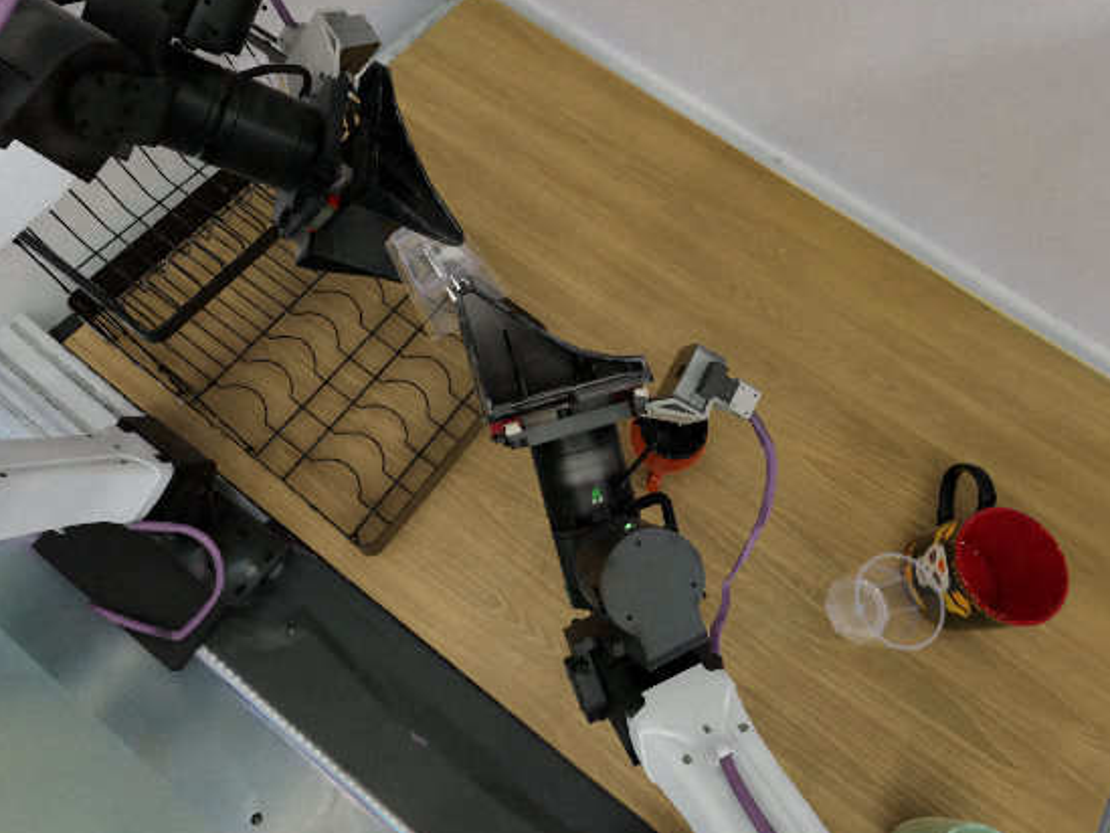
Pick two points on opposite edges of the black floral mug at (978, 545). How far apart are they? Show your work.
Physical span ≈ 16.1 cm
Edges: (942, 477), (1021, 626)
Span in the image = sqrt((1021 - 942)^2 + (626 - 477)^2) = 169 px
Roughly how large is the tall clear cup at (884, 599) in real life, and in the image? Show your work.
Physical span ≈ 10.7 cm
Edges: (827, 594), (943, 605)
Span in the image = sqrt((943 - 827)^2 + (605 - 594)^2) = 117 px
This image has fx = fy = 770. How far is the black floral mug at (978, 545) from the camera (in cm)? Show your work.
Depth = focal length * physical span / span in the image = 770 * 16.1 / 169 = 73.4 cm
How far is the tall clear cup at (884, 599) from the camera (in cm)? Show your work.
Depth = focal length * physical span / span in the image = 770 * 10.7 / 117 = 70.4 cm
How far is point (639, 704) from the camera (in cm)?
42.7
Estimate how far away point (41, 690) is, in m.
0.688
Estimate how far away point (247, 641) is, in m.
0.717
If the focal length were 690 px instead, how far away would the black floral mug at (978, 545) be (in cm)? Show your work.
Depth = focal length * physical span / span in the image = 690 * 16.1 / 169 = 65.7 cm
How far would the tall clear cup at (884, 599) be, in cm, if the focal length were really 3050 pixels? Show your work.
Depth = focal length * physical span / span in the image = 3050 * 10.7 / 117 = 278.9 cm
